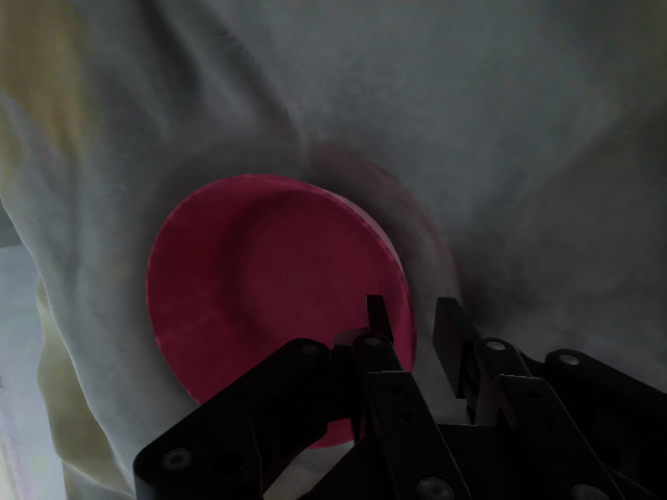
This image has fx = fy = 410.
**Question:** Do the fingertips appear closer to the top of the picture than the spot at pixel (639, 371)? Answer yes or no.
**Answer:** yes

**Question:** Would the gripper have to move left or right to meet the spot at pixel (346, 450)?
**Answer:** left

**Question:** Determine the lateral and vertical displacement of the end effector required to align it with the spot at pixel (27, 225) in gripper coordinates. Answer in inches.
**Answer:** left: 7.5 inches; up: 1.1 inches

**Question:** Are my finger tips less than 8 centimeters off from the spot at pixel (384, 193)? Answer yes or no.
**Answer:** yes

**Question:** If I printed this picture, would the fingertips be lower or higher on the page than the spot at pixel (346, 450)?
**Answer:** higher

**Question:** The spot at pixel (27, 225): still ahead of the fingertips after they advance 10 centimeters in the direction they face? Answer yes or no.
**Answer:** no

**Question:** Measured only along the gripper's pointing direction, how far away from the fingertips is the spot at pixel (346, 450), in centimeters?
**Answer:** approximately 4.5 centimeters

